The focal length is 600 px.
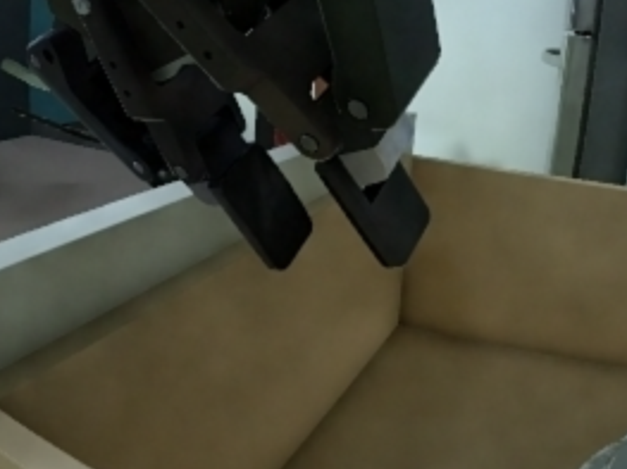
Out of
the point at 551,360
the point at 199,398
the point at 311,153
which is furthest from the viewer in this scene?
the point at 551,360

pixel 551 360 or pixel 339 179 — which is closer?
pixel 339 179

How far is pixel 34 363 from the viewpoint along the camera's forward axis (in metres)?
0.173

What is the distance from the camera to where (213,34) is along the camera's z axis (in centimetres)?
12.0

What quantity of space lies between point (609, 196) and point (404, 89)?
1.126ft

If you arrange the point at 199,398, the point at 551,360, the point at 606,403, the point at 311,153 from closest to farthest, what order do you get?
the point at 311,153
the point at 199,398
the point at 606,403
the point at 551,360

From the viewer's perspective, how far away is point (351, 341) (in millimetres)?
412

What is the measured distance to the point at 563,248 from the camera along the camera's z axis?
42.6 cm

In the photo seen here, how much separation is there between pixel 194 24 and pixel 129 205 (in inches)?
4.64

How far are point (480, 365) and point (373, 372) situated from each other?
0.276 feet

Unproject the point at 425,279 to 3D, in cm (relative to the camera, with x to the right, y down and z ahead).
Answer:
(9.1, 3.8, 48.7)

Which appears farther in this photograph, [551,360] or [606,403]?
[551,360]

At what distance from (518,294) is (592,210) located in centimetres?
9.0

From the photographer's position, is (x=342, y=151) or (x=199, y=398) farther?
(x=199, y=398)

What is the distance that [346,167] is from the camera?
0.143m

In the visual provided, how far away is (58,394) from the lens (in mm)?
176

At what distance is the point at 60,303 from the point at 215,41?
11.1cm

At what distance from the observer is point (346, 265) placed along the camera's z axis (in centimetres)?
37.8

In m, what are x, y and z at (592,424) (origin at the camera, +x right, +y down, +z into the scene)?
(0.183, 0.136, 0.367)

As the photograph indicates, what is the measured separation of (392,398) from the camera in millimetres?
408

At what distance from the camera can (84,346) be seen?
0.185m

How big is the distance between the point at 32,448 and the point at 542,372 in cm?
38.8

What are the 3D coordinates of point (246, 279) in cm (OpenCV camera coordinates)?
(-3.0, 2.0, 27.0)
